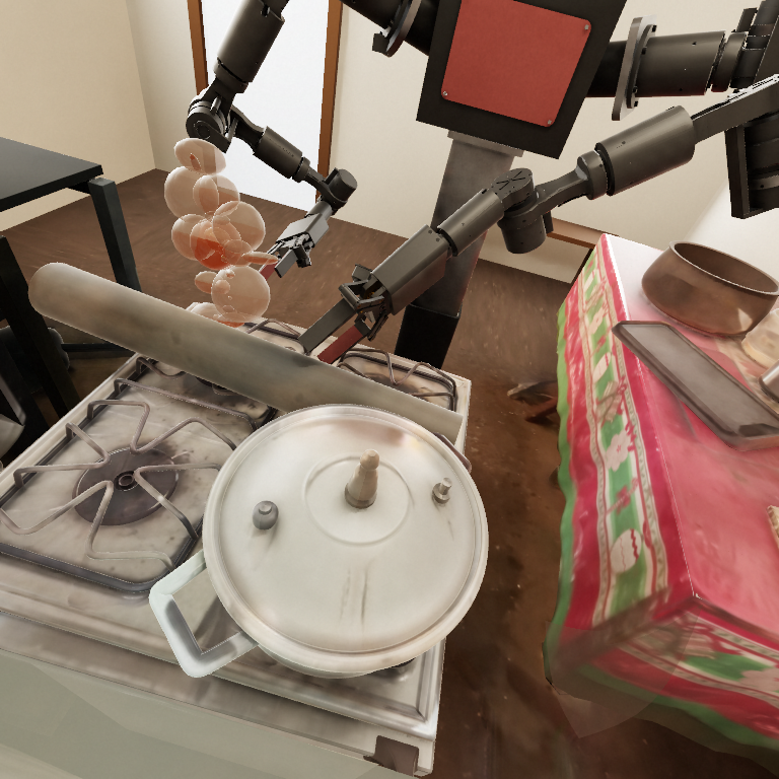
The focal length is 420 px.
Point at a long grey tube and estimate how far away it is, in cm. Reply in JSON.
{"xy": [136, 315], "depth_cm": 54.1}
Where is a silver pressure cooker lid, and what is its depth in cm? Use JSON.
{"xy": [392, 567], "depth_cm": 32.4}
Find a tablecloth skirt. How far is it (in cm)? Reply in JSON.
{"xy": [576, 355], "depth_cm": 155.0}
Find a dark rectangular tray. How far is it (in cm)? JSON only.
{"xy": [725, 405], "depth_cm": 96.9}
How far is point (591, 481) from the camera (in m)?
1.08
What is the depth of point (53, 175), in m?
1.26
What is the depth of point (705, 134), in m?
0.52
